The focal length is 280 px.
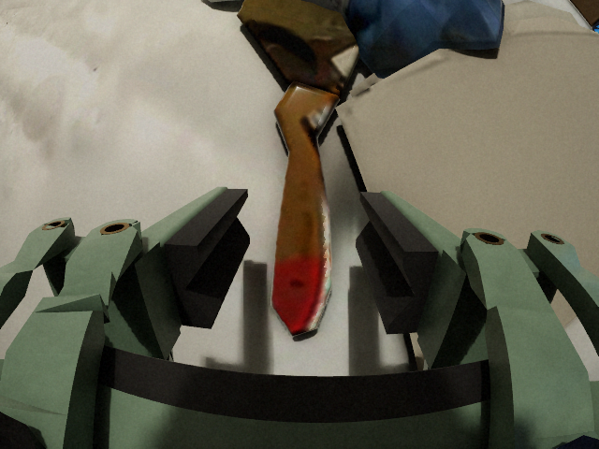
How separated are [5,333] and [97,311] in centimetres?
30.1

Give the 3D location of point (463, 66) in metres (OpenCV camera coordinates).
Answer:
(0.094, -0.090, 0.121)

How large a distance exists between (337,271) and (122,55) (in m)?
0.20

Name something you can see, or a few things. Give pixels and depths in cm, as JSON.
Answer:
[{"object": "red tipped paint brush", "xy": [304, 290], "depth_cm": 12.7}]

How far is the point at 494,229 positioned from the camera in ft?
0.42

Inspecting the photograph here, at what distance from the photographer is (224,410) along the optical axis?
0.062 ft

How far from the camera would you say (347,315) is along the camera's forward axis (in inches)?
5.45

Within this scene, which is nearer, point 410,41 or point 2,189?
point 410,41

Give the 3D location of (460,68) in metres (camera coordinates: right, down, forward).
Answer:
(0.091, -0.088, 0.121)

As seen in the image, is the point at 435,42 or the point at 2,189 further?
the point at 2,189

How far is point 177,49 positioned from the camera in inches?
5.43

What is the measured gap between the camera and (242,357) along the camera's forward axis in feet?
0.46

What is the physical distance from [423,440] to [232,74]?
0.544 feet

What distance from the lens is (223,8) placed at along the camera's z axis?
0.14m

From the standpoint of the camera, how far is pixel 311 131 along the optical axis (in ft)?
0.41

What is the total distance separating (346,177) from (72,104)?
197 mm

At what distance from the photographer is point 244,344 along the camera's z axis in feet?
0.46

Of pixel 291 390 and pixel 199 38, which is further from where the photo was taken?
pixel 199 38
